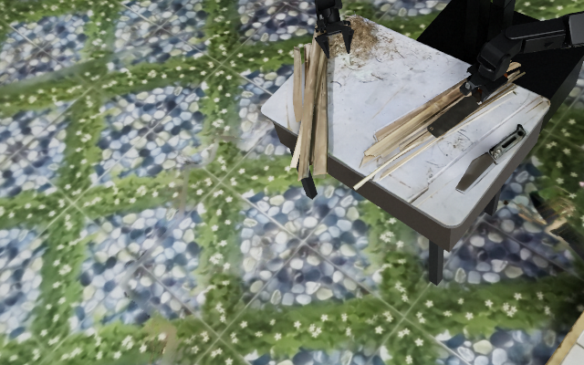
Between the small knife at (499, 149) and pixel (342, 46), the one that comes first in depth is the small knife at (499, 149).
The brown slat at (298, 104) appears at a camera distance of one hundred ninety-seven centimetres.
The segment joining the small knife at (499, 149) and the brown slat at (298, 104) has a length of sixty-five centimetres.
The broad knife at (461, 109) has a depth from the camera of one hundred seventy-four centimetres.
Of the two, pixel (318, 10) and pixel (505, 36), the one nearest the camera is pixel (505, 36).
